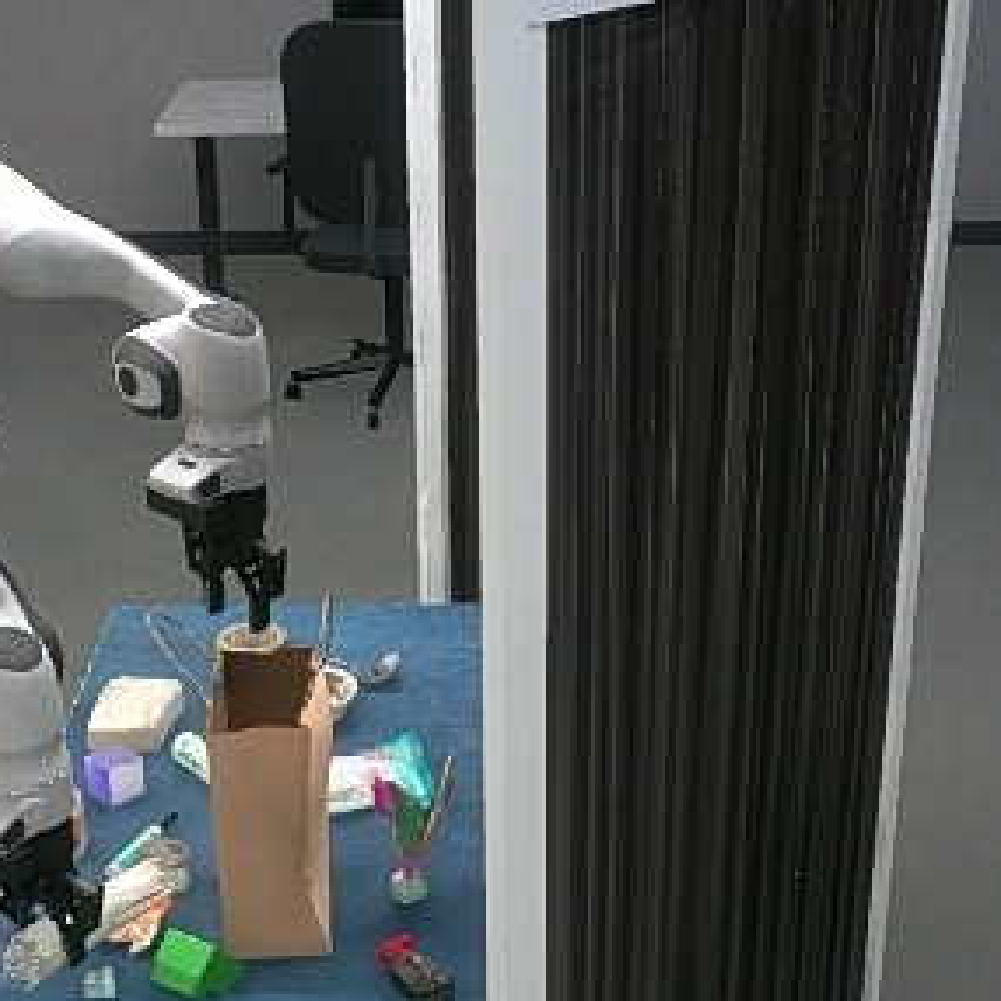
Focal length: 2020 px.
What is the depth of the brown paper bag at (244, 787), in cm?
217.8
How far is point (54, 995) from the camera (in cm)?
206.3
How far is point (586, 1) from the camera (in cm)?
115.3
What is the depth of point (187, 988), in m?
2.030
